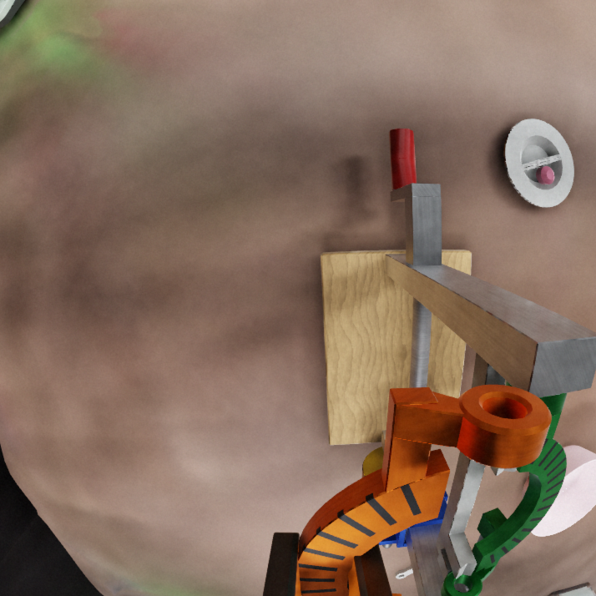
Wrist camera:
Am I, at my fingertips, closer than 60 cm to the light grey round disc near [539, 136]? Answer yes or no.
Yes.
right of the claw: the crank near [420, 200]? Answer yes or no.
Yes.
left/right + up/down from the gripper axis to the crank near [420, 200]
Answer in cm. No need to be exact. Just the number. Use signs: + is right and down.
[5, -12]
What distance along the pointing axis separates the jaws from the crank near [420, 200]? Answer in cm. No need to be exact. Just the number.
9
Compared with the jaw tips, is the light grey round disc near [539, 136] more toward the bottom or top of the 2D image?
Top.
